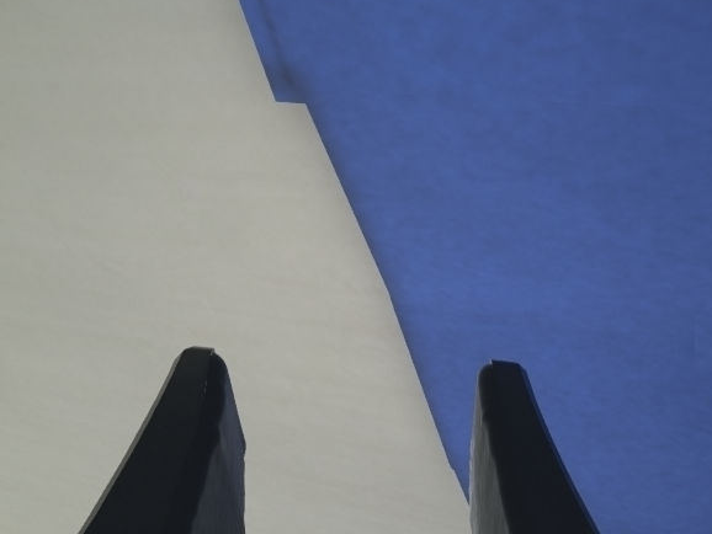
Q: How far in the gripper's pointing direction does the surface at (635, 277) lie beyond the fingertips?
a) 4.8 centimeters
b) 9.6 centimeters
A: a) 4.8 centimeters
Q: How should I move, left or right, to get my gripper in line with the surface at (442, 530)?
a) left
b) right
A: b) right
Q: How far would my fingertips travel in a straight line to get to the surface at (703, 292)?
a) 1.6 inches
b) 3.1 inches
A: b) 3.1 inches
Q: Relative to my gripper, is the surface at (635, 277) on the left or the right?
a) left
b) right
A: b) right
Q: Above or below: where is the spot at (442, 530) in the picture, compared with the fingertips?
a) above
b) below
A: b) below
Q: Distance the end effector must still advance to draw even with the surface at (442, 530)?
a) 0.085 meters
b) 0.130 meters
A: a) 0.085 meters
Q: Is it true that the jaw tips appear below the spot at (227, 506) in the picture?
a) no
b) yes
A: a) no
